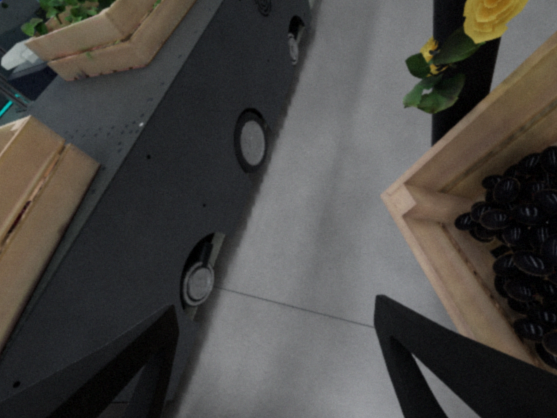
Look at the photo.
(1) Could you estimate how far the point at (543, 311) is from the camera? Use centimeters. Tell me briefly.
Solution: Close to 25.5 centimetres.
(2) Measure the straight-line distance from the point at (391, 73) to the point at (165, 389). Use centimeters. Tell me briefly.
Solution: Roughly 120.2 centimetres.
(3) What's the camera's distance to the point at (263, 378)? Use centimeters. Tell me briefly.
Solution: Maybe 72.4 centimetres.
